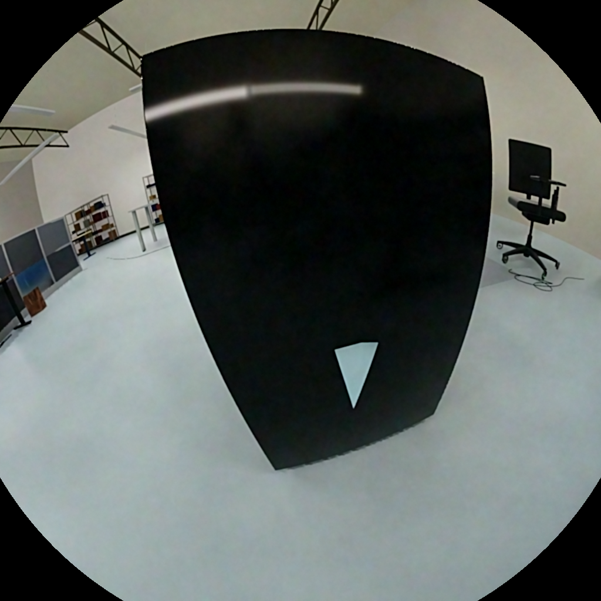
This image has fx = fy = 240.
Q1. Find out if the spot at pixel column 182, row 205 is farther than 20 inches from the camera
A1. No.

Q2. What's the camera's distance to the large box seen at column 341, row 188? Use a full sentence.
A2. Looking through the camera, the large box seen at column 341, row 188 is about 9.2 inches away.

Q3. Does the spot at pixel column 201, row 412 or the spot at pixel column 358, row 318 sit farther from the camera? Use a full sentence.
A3. Of the pair the spot at pixel column 201, row 412 and the spot at pixel column 358, row 318, the one farther out is the spot at pixel column 201, row 412.

Q4. Identify whichever of the spot at pixel column 61, row 428 and the spot at pixel column 216, row 353 lies farther from the camera. Use a full sentence.
A4. In this photo, of the spot at pixel column 61, row 428 and the spot at pixel column 216, row 353, the more distant one is the spot at pixel column 61, row 428.

Q5. In this photo, does the spot at pixel column 347, row 145 lie less than 20 inches from the point the shot was taken from?
A5. Yes.

Q6. What's the distance to the spot at pixel column 430, row 150 from the camera position? Use a full sentence.
A6. The spot at pixel column 430, row 150 lies at roughly 9.0 inches from the camera.

Q7. Can you measure the spot at pixel column 347, row 145 to the large box seen at column 341, row 188? Use a full sentence.
A7. distance from the spot at pixel column 347, row 145 to the large box seen at column 341, row 188 is roughly 1.9 inches

Q8. Give an estimate of the distance between the spot at pixel column 61, row 428 and the spot at pixel column 358, row 318. Use a full sentence.
A8. Measured point to point, the spot at pixel column 61, row 428 and the spot at pixel column 358, row 318 are 51.7 inches apart.

